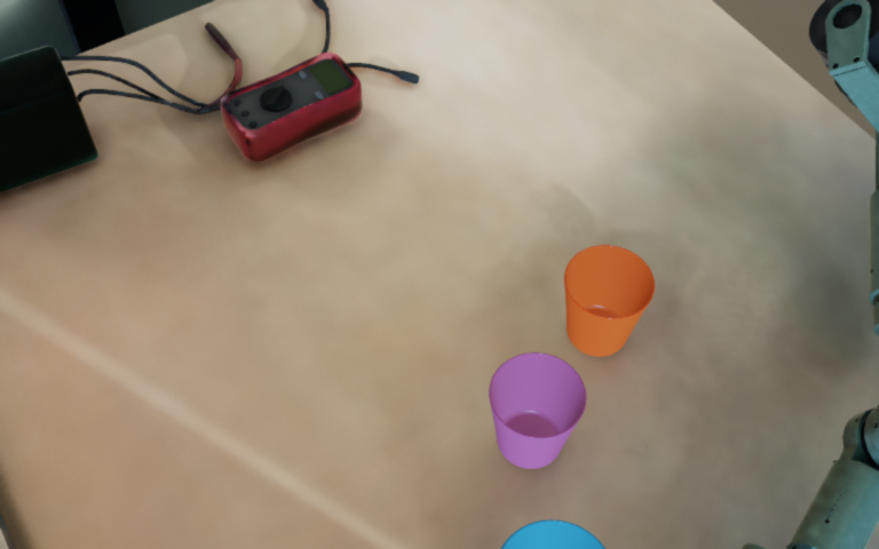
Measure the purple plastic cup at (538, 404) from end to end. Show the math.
Physical span ~ 9.6 cm
Endpoints: (530, 352), (549, 463)
Apparent span = sqrt((549 - 530)**2 + (463 - 352)**2) = 113 px
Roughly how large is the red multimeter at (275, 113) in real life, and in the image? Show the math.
Physical span ~ 14.6 cm
Endpoints: (229, 135), (356, 77)
Apparent span = sqrt((356 - 229)**2 + (135 - 77)**2) = 140 px
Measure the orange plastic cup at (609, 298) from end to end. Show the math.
Physical span ~ 10.2 cm
Endpoints: (609, 244), (609, 355)
Apparent span = 355 - 244 = 111 px
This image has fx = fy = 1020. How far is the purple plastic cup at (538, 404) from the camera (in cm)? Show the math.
Depth = focal length * physical span / apparent span = 1020 * 9.6 / 113 = 86.7 cm
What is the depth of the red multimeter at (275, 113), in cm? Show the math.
Depth = focal length * physical span / apparent span = 1020 * 14.6 / 140 = 106.4 cm
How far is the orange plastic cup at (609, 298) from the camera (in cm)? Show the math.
Depth = focal length * physical span / apparent span = 1020 * 10.2 / 111 = 93.7 cm
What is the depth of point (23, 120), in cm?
98.5
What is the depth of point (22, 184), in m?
1.044
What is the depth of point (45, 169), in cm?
104.3
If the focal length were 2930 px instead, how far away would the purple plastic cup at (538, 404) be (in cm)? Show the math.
Depth = focal length * physical span / apparent span = 2930 * 9.6 / 113 = 248.9 cm
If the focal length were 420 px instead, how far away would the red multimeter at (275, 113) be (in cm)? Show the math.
Depth = focal length * physical span / apparent span = 420 * 14.6 / 140 = 43.8 cm
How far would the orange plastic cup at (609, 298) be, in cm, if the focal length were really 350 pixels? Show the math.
Depth = focal length * physical span / apparent span = 350 * 10.2 / 111 = 32.2 cm
